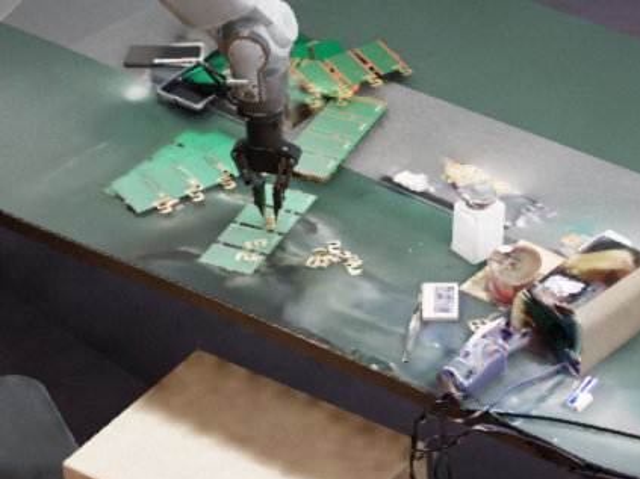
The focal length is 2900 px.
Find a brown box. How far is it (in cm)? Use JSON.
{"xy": [628, 281], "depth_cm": 365.9}
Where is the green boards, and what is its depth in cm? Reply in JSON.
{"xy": [321, 74], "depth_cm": 418.4}
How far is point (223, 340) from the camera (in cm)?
495.8
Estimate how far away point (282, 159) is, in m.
3.827
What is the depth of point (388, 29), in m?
4.323
